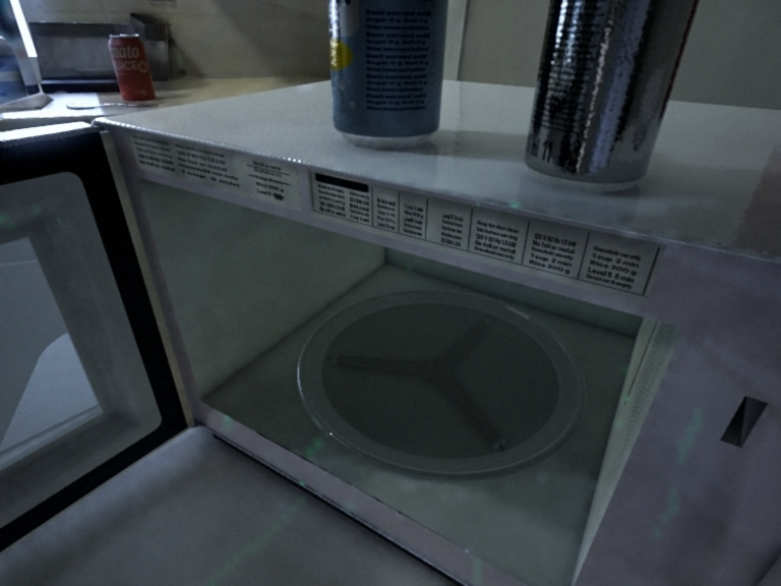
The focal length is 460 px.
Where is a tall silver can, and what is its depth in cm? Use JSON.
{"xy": [625, 42], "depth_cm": 17.4}
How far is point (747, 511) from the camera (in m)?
0.20
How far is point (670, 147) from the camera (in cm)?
28.1
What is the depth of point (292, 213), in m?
0.27
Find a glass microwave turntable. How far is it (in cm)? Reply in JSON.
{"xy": [479, 355], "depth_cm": 51.6}
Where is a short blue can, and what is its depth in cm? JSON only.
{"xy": [403, 112], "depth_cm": 25.3}
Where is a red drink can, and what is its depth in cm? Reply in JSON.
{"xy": [132, 53], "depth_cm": 94.0}
